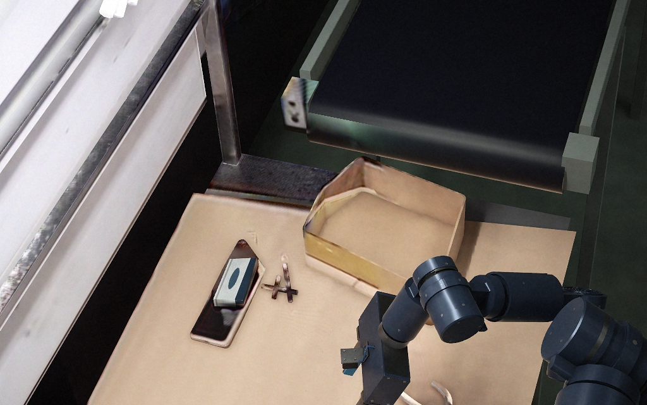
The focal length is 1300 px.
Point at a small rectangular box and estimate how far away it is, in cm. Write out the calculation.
Location: (234, 288)
Edges: (222, 277), (250, 287)
Size in the image = √((250 − 222)² + (287 − 277)²) = 30 px
True size ≈ 5.4 cm
Depth = focal length × true size ÷ size in the image = 1300 × 5.4 ÷ 30 = 234.0 cm
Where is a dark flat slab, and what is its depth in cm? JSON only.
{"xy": [217, 321], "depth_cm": 229.8}
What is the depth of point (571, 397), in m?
1.567
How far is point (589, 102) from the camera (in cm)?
217.4
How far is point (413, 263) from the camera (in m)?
2.370
